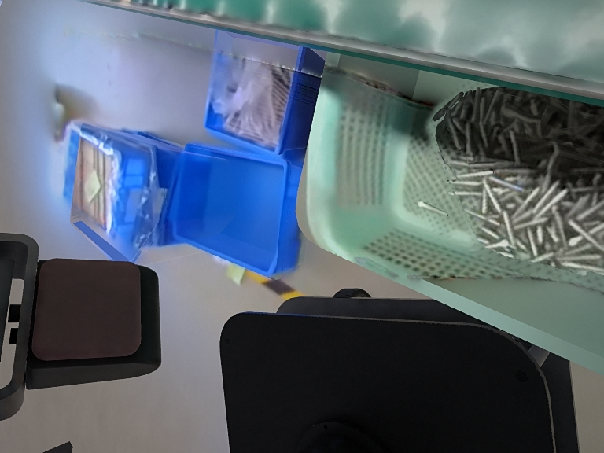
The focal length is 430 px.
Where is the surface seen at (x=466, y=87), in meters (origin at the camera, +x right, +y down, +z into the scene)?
(0.112, -0.094, 0.295)

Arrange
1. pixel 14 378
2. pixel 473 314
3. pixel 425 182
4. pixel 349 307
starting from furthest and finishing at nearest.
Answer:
pixel 349 307
pixel 425 182
pixel 473 314
pixel 14 378

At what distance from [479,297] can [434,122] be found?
0.136 m

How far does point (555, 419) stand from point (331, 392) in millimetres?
304

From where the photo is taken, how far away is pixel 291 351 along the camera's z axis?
2.239ft

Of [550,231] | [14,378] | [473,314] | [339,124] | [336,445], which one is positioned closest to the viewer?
[14,378]

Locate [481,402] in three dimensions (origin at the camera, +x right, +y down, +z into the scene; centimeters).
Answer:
(20.8, 20.4, 50.2)

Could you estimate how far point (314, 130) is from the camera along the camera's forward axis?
0.291 meters

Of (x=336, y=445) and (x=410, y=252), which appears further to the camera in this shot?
(x=336, y=445)

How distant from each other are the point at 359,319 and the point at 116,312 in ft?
1.744

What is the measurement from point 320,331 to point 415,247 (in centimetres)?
38.8

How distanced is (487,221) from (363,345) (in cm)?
35.9

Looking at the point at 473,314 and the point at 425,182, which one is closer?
the point at 473,314

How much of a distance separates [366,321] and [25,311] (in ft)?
1.759

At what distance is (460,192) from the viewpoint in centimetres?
29.3

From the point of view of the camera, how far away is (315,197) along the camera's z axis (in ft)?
0.982

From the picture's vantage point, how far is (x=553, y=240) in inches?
10.21

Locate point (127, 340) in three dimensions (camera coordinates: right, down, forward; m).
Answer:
(-0.037, 0.024, 0.093)

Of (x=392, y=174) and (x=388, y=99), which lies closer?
(x=388, y=99)

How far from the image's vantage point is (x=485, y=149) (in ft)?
0.921

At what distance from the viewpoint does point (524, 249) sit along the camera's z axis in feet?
0.888

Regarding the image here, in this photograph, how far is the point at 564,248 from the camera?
0.256 m

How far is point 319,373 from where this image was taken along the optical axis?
64.9 centimetres
